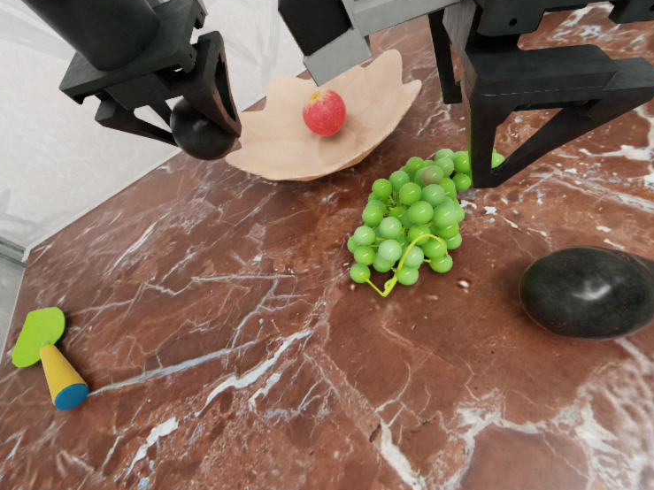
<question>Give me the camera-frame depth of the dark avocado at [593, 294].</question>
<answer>0.158 meters from the camera.</answer>
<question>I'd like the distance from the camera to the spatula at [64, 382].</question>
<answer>I'd estimate 0.290 meters.</answer>
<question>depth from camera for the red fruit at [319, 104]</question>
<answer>About 0.358 meters.</answer>
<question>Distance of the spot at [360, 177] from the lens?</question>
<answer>The spot at [360, 177] sits about 0.350 meters away.</answer>
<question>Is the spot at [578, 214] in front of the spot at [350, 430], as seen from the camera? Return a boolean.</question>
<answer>false</answer>
